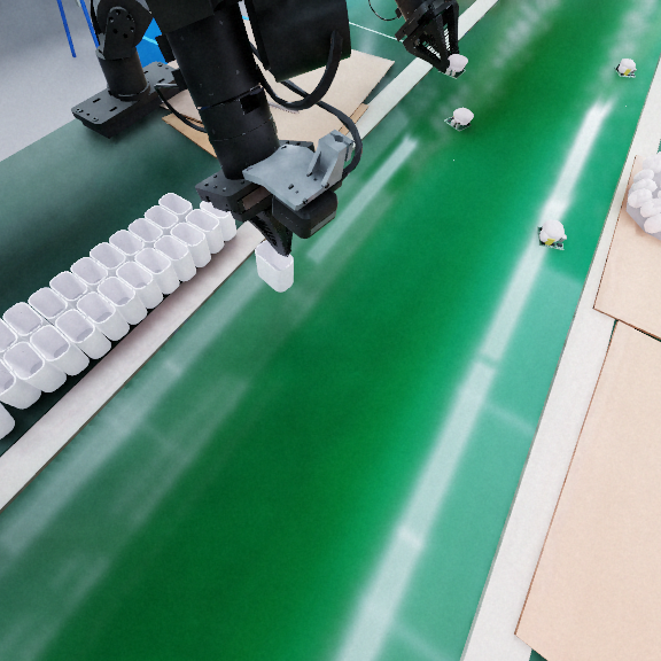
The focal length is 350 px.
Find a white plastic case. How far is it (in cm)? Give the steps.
Location: (279, 271)
Endpoints: (256, 246), (292, 282)
Span in pixels = √((292 − 256)² + (282 − 246)²) = 51 px
Physical span ≈ 5.7 cm
Depth = focal length × physical span ÷ span in pixels = 350 × 5.7 ÷ 51 = 39.1 cm
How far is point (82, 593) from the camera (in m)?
0.301
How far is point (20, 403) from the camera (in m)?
0.356
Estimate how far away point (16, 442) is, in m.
0.352
